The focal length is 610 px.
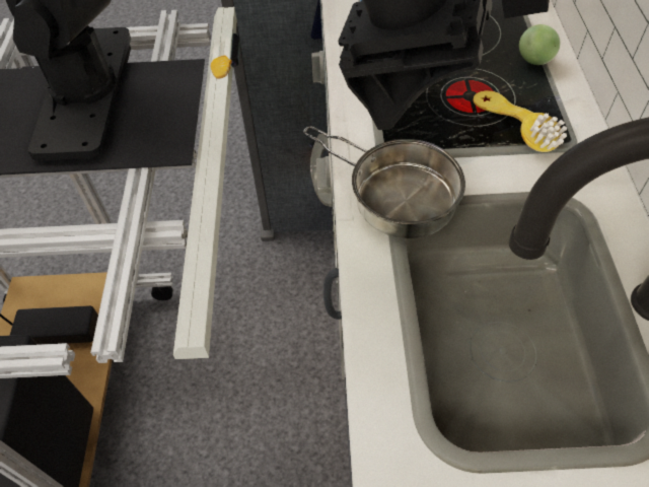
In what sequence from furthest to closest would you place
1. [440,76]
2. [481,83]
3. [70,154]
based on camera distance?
[481,83]
[70,154]
[440,76]

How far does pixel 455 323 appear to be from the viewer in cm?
55.9

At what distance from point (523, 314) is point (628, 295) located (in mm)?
94

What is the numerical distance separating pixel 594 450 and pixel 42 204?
1332mm

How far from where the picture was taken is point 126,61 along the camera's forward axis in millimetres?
695

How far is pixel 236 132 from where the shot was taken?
1.547 m

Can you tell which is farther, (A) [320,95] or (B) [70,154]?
(A) [320,95]

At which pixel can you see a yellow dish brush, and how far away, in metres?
[549, 136], 0.569 metres

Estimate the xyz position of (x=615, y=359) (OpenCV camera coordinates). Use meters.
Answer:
(0.230, 0.092, 0.486)

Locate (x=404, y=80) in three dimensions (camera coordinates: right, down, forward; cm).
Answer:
(6.0, -12.3, 46.4)

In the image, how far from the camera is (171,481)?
104.4cm

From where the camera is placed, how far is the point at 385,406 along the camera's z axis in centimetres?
44.7

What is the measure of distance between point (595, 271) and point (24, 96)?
23.47 inches

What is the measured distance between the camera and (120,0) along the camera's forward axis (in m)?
1.917

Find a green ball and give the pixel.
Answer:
(536,40)

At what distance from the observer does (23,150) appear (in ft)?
1.997

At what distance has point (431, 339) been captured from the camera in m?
0.550

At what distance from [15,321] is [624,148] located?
3.476 feet

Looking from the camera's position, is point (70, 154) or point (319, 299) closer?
point (70, 154)

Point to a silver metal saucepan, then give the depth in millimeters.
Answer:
(403, 181), 568 millimeters
